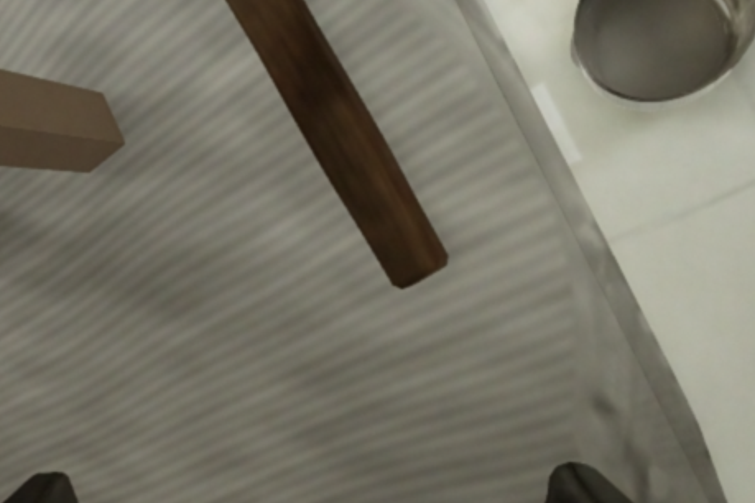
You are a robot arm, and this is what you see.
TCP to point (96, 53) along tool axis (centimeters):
38.6
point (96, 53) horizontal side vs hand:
left
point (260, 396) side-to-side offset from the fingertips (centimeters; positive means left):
+2.7
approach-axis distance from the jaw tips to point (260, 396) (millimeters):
230
